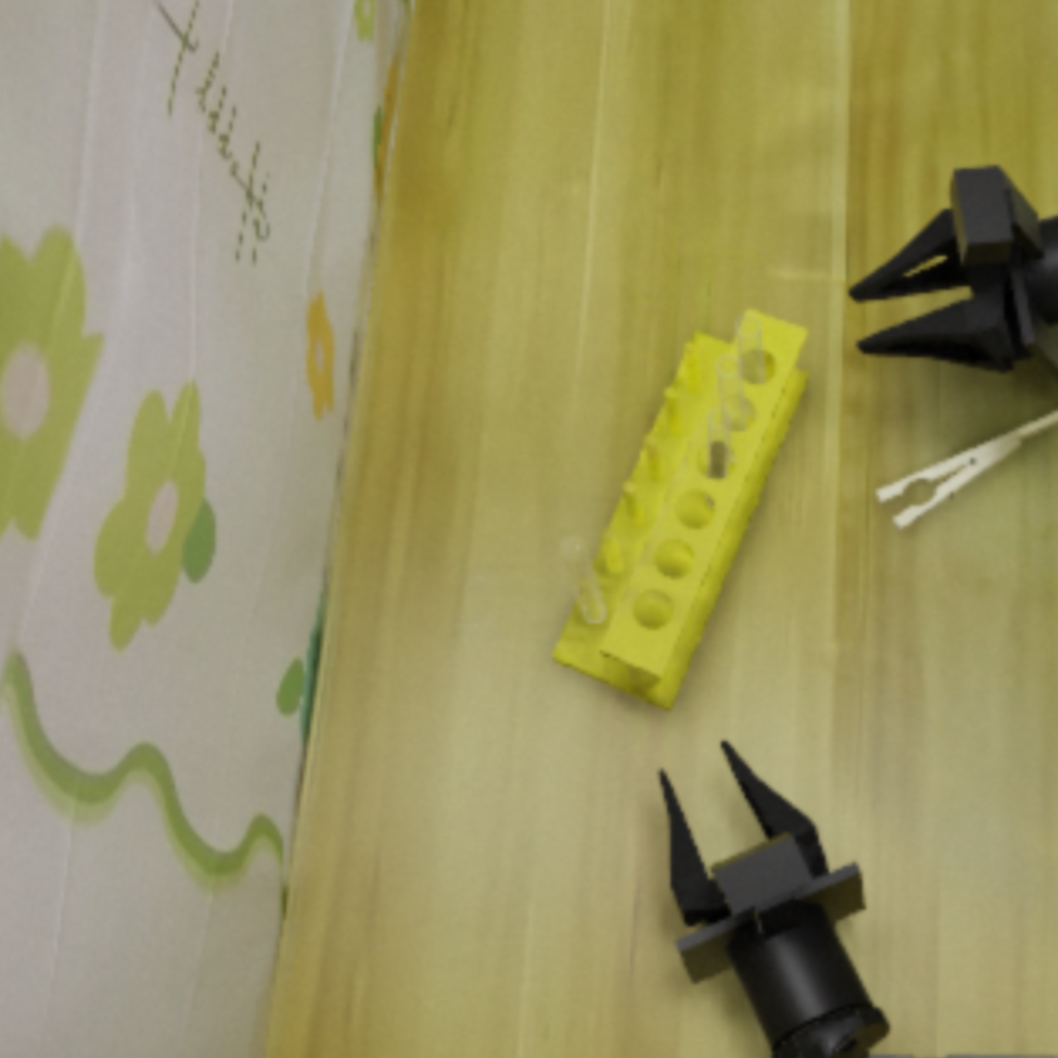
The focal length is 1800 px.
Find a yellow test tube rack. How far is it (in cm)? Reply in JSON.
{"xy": [651, 618], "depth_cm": 110.1}
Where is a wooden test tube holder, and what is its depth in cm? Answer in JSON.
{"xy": [999, 446], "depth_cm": 110.5}
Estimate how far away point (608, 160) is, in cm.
124.9
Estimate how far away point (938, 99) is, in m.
1.219
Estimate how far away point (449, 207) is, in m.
1.258
